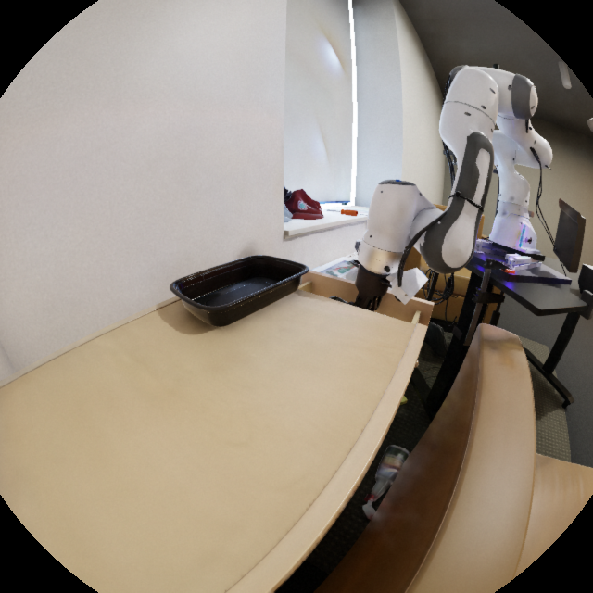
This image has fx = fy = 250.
(1) does the point at column 248, row 458 sit closer to the lens than the point at column 262, row 49 does
Format: JSON
Solution: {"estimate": true}
(2) does the black plastic tray at pixel column 239, row 288 sit closer to the lens than the dark red cap at pixel column 298, row 209 does
Format: JSON
Solution: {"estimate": true}
(3) does the dark rectangular panel at pixel column 566, row 239 sit closer to the lens than the point at column 243, row 553 does
Format: JSON
Solution: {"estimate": false}
(4) does the point at column 283, row 233 sit closer to the lens than the point at column 402, row 435 does
Format: JSON
Solution: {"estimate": true}
(5) does the point at column 329, row 299 sit closer to the lens than the point at column 197, row 330 does
Format: JSON
Solution: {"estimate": false}
(6) In three-dimensional space, how far apart are the black plastic tray at pixel column 239, row 288 and the dark red cap at pixel column 298, row 209, in inches? Format: JSON
Solution: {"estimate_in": 27.3}
(7) Estimate the true distance between the point at column 243, row 553 and the dark rectangular panel at pixel column 566, row 239. In inches, please. Format: JSON
Solution: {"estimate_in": 40.6}
(8) How far from the point at column 283, row 233 is the point at column 197, row 330, in inches? Format: JSON
Solution: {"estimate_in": 19.5}
